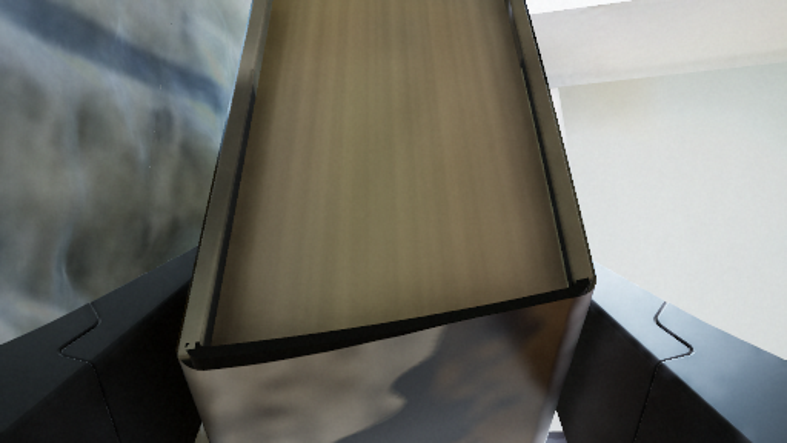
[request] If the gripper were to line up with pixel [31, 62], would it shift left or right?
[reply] Left
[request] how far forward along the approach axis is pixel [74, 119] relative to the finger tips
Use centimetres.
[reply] 5.6 centimetres
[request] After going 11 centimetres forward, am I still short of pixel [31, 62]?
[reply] No
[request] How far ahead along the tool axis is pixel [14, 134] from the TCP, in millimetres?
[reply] 38 millimetres
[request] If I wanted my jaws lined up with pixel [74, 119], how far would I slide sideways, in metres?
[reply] 0.080 metres left
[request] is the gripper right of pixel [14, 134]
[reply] Yes
